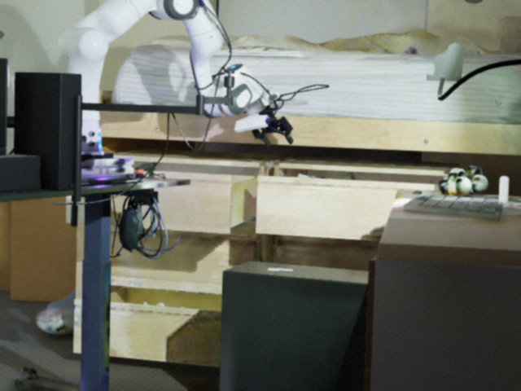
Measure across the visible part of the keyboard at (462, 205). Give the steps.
Actual span ~ 22.6 cm
Endpoints: (411, 200), (502, 210)
Span in the image = sqrt((502 - 411)**2 + (210 - 200)**2) = 92 px
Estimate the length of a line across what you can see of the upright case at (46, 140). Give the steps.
Actual span ~ 31.2 cm
Endpoints: (46, 189), (48, 72)
Span in the image = sqrt((48 - 46)**2 + (189 - 72)**2) = 117 px
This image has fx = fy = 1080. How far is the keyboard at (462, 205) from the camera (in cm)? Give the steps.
Depth = focal length * actual span / span in the image = 1080 * 22.6 / 92 = 265.3 cm
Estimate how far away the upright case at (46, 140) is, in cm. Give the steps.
Depth = focal length * actual span / span in the image = 1080 * 31.2 / 117 = 288.0 cm
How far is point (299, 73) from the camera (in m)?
3.968
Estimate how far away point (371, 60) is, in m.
3.947
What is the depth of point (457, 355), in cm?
201.1
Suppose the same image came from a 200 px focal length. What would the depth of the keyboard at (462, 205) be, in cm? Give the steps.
Depth = focal length * actual span / span in the image = 200 * 22.6 / 92 = 49.1 cm
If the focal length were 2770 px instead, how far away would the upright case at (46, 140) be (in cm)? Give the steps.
Depth = focal length * actual span / span in the image = 2770 * 31.2 / 117 = 738.7 cm
